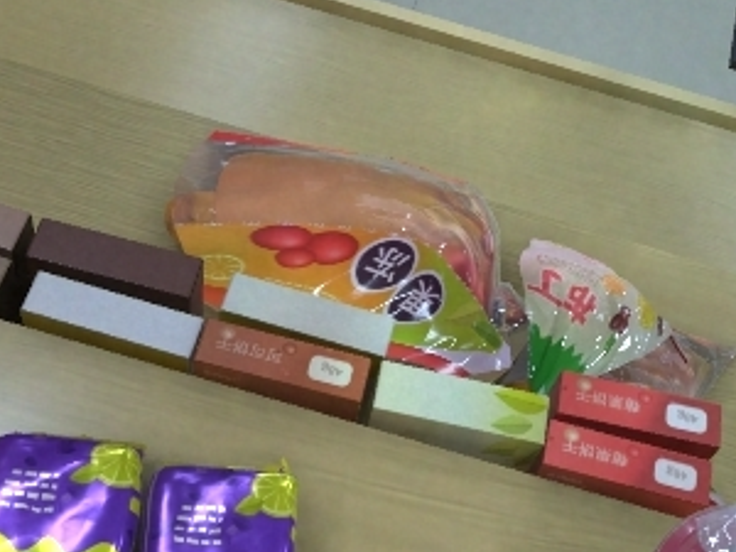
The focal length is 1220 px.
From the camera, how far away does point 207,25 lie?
1058 mm

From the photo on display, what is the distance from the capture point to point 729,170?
41.33 inches

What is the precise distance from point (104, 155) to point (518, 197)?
14.17 inches

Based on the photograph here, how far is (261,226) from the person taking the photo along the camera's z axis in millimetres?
706

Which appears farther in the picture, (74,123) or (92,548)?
(74,123)

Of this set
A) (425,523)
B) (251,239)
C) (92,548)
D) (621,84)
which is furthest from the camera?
(621,84)

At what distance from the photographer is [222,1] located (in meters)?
1.074

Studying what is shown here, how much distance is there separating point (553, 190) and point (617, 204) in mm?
55

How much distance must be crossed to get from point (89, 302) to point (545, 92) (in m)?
0.600

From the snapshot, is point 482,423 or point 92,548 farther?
point 482,423

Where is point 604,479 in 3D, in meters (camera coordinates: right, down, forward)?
(0.108, 0.092, 0.553)

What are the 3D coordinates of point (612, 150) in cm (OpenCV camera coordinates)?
(20.9, -10.7, 104.4)

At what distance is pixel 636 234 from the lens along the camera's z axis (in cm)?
100.4

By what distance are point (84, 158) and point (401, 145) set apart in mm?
305

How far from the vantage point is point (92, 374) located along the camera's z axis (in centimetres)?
56.3

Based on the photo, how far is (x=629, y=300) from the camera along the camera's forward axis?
70.7 centimetres

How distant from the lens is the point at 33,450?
0.492m
